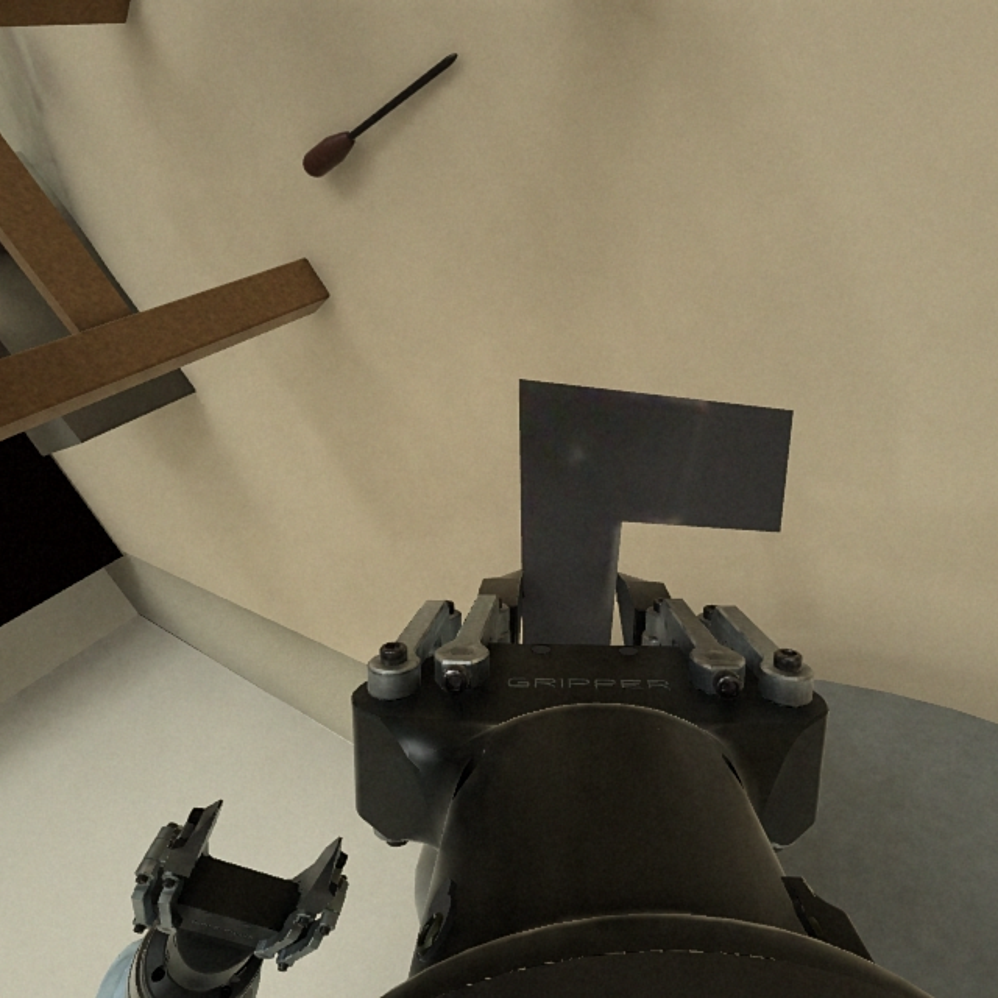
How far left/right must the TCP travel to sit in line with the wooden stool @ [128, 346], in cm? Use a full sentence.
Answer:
The TCP must translate sideways to align with the wooden stool, by 28.9 cm to the left.
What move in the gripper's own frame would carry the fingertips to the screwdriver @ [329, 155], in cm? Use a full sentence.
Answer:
Relative to the gripper's fingertips, the screwdriver is positioned 15.4 cm to the left, 22.6 cm up and 21.5 cm forward.
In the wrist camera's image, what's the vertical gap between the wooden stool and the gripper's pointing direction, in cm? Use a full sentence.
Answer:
To line the gripper up with the wooden stool in its own frame, it must move 10.0 cm up.
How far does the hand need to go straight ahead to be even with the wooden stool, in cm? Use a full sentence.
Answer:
For the fingertips to be even with the wooden stool, the arm must advance 19.5 cm.
